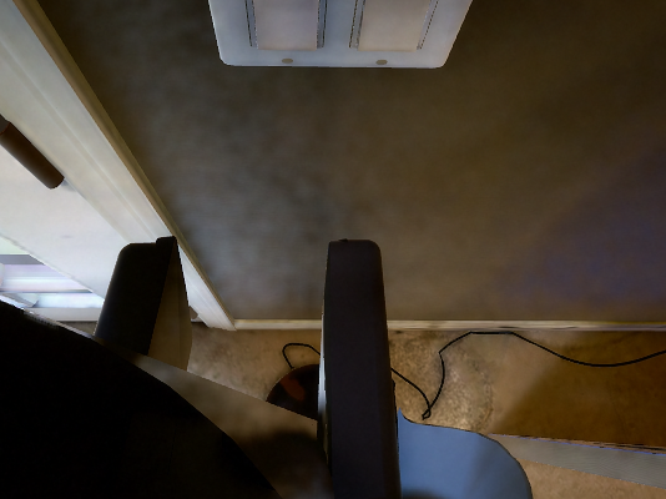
Operator: In terms of distance to the camera, which is greater: the spot at (568, 124) or the spot at (332, 62)? Format: JSON
Robot: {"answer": "spot at (568, 124)"}
Operator: what's the real distance the spot at (28, 106) to the spot at (161, 248)
[m] Format: JSON
Robot: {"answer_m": 0.345}
Operator: Which is closest to the camera between the spot at (610, 354) and the spot at (161, 248)? Format: JSON
Robot: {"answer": "spot at (161, 248)"}
